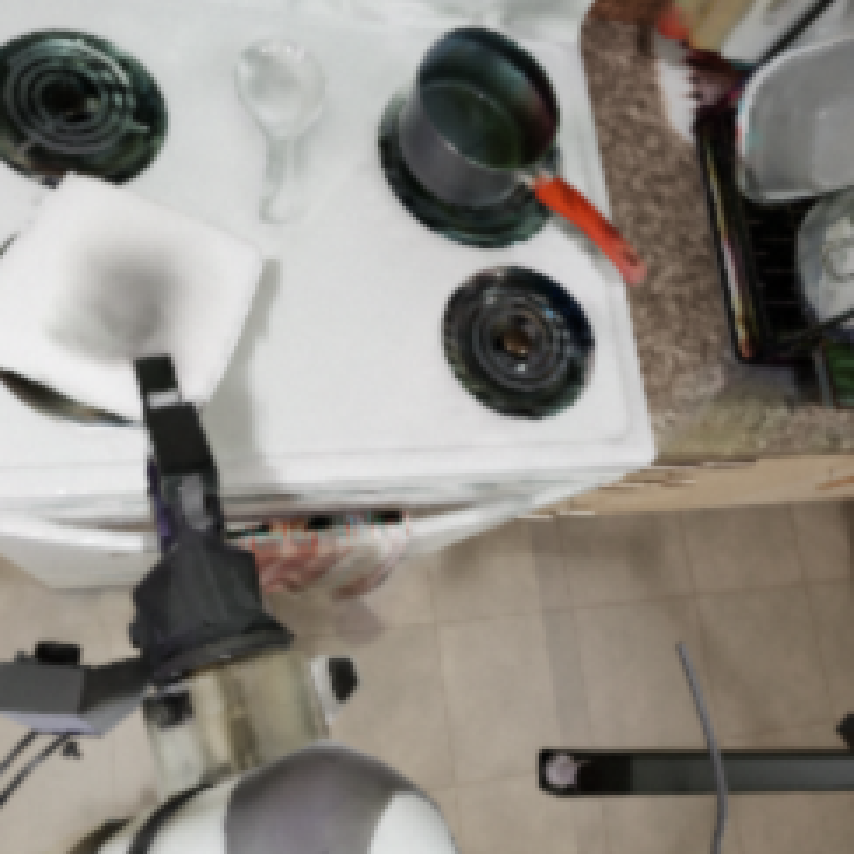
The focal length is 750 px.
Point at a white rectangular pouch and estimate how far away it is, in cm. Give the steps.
Location: (148, 281)
Edge pixels: (3, 255), (233, 347)
Apparent span = sqrt((233 - 3)^2 + (347 - 255)^2) = 248 px
Physical span: about 14.4 cm
Depth = focal length * physical span / apparent span = 750 * 14.4 / 248 = 43.5 cm
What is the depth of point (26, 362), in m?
0.42
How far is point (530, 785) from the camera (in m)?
1.68
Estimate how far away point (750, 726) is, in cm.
185.5
